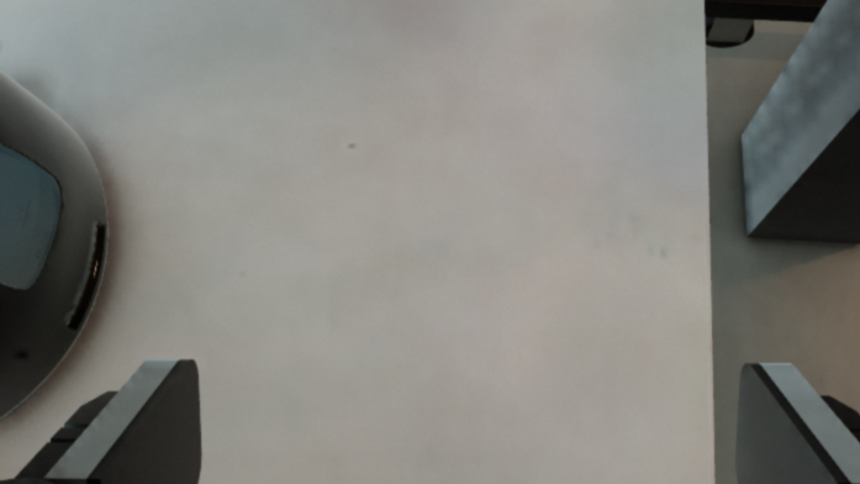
remaining stroke from the fingertips to the point at <397, 420>:
19.5 centimeters
the point at <397, 420> offset from gripper (L/R):
Left 2.9 centimeters
the point at <471, 203> forward offset from the fingertips along the tool axis:
24.3 centimeters
finger alignment to the point at <474, 27>:
Right 0.2 centimeters, up 4.8 centimeters
